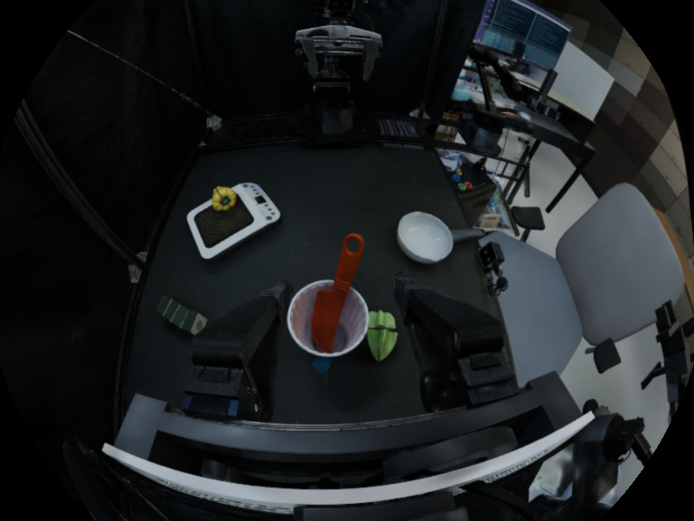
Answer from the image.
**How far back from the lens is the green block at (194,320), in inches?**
13.8 in

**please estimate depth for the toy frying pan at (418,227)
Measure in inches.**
20.2 in

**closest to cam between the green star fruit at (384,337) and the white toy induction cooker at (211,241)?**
The green star fruit

